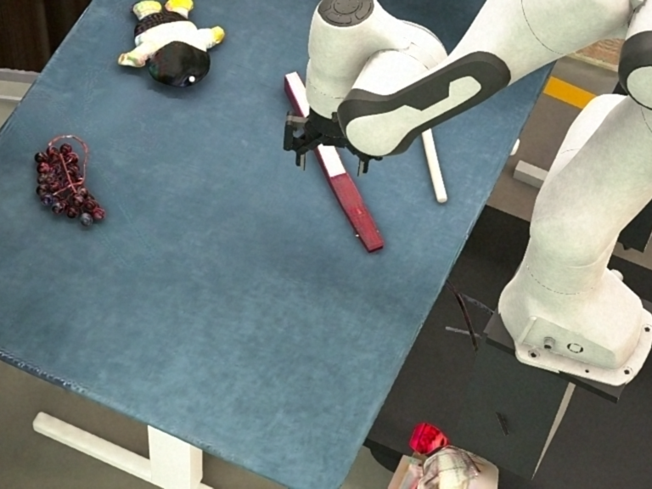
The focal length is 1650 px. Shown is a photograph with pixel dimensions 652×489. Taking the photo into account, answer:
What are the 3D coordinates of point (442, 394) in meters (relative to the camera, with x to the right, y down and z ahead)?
(0.209, 0.268, 2.964)

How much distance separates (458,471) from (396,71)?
0.867 meters

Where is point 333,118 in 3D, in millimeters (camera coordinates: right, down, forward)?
(9, -165, 2159)

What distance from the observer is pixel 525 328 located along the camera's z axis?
2.322m

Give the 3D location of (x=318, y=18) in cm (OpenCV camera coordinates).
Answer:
(-0.9, -28.2, 205.8)

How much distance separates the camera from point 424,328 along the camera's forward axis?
9.961 feet

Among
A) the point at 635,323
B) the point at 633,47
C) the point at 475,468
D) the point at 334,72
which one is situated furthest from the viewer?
the point at 475,468

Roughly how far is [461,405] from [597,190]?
3.291ft

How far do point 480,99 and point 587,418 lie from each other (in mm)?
1157

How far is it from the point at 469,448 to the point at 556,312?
0.464 meters

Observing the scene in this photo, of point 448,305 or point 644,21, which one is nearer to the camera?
point 644,21

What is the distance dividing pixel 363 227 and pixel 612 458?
0.753 meters

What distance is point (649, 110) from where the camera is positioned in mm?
1925

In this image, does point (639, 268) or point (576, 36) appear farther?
point (639, 268)

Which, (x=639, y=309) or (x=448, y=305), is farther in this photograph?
(x=448, y=305)

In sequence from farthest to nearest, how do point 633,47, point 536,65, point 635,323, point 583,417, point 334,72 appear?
point 583,417 > point 635,323 > point 334,72 > point 536,65 > point 633,47

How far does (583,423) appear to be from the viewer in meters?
2.949

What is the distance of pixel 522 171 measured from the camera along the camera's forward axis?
3.380 meters

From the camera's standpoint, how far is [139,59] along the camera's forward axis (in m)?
2.586

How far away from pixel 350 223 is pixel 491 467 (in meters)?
0.509

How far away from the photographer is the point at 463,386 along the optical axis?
9.759ft

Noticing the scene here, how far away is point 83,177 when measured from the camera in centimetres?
245.1

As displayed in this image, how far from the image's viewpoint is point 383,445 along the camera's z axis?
2902 mm
